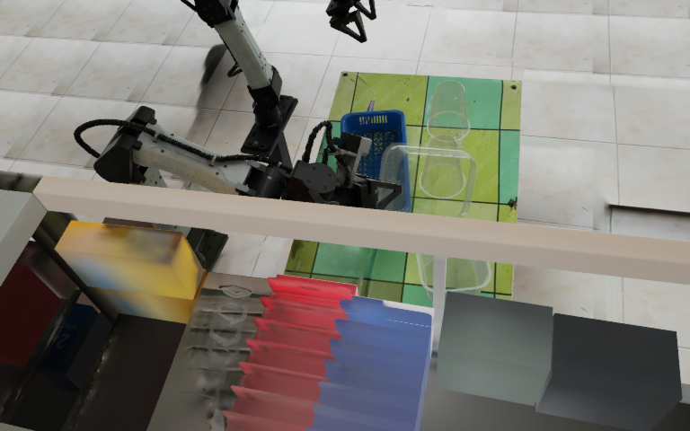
(1) Depth check: which is nearer the camera, the spot at 251,92 or the spot at 349,205?
Solution: The spot at 349,205
(2) Please report the distance between the lens and the spot at 174,142. Use cm.
Solution: 93.8 centimetres
(3) How far does the camera sit from the clear round cup @ 446,99, in cm?
Solution: 138.3 centimetres
